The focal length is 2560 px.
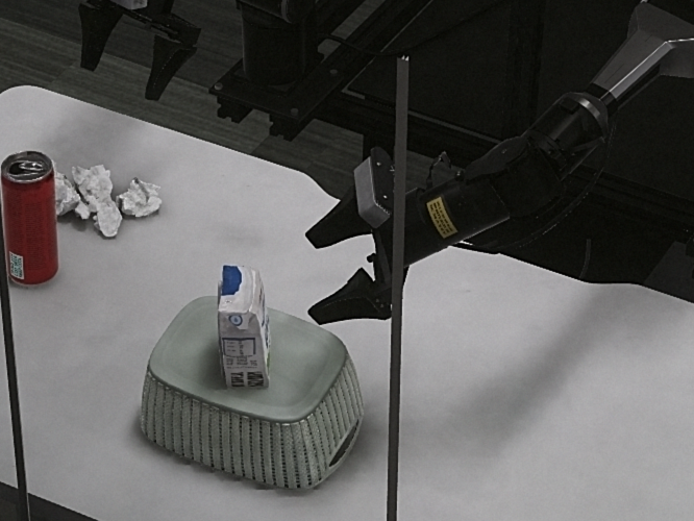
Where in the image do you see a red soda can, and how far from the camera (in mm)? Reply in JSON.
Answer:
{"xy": [34, 239], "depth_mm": 2735}

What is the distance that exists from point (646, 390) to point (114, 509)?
57.4 centimetres

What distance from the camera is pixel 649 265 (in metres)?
3.24

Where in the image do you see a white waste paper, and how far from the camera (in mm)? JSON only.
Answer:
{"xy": [149, 201], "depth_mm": 2883}

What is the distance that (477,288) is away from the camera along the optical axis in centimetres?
279.7

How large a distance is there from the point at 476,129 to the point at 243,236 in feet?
1.14

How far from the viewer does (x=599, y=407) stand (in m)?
2.65

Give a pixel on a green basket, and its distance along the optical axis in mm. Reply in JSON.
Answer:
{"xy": [174, 361], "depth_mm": 2536}

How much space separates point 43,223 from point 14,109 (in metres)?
0.35

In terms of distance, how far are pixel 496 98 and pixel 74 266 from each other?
1.939 ft

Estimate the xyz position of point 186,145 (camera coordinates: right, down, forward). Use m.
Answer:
(-0.188, -0.135, 2.993)

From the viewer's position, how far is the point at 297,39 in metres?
2.98

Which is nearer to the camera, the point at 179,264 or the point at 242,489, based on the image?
the point at 242,489

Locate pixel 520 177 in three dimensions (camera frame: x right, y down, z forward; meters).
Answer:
(0.159, -0.076, 2.344)

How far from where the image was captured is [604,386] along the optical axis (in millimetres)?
2674

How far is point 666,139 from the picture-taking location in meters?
3.03

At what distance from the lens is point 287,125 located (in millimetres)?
3009

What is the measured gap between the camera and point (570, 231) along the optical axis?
328.8 centimetres

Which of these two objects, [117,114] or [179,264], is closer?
[179,264]

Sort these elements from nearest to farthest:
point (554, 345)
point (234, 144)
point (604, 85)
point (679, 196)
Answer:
point (604, 85) → point (554, 345) → point (679, 196) → point (234, 144)
